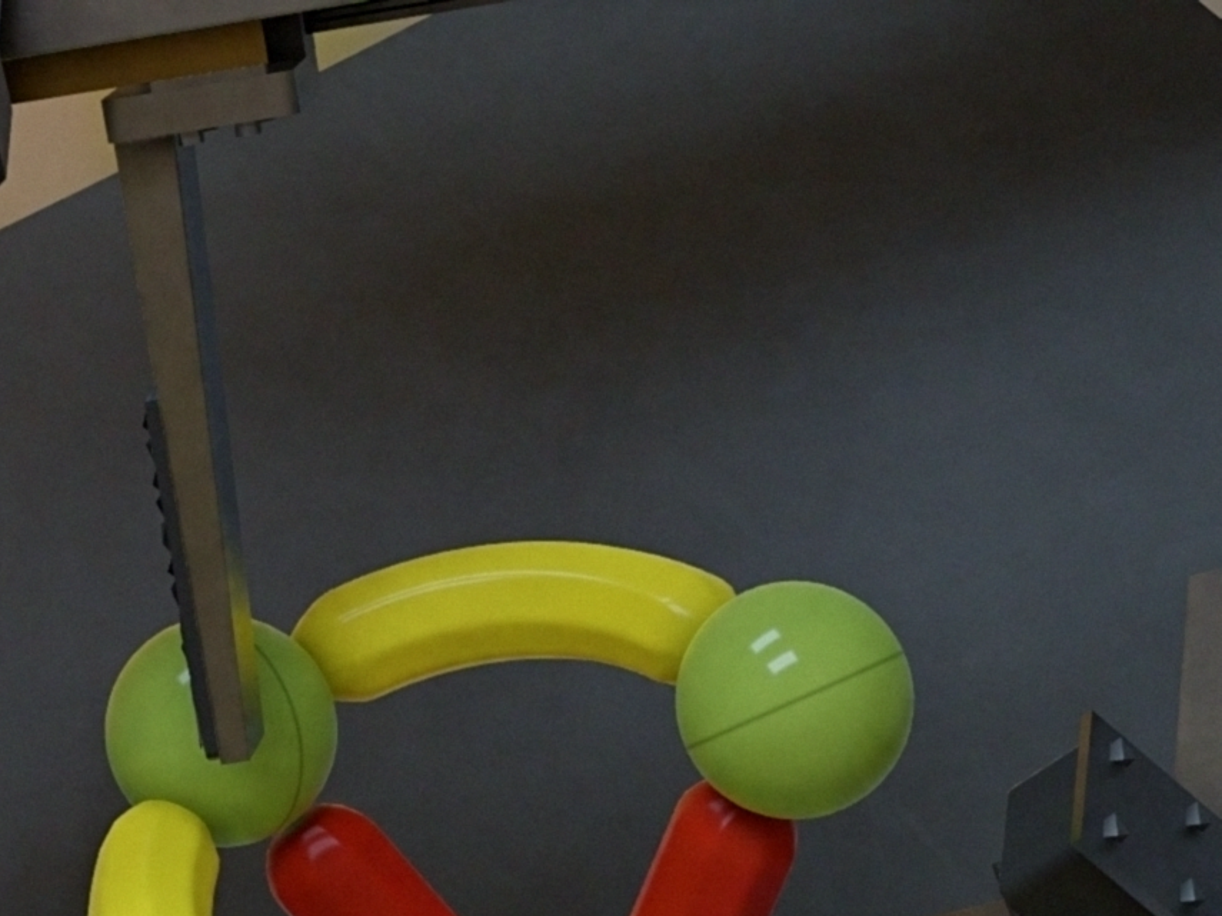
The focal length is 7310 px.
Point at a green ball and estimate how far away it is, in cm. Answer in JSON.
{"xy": [765, 730], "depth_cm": 103.7}
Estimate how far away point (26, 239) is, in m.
1.455
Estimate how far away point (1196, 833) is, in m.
1.043
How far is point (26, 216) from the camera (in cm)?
146.1
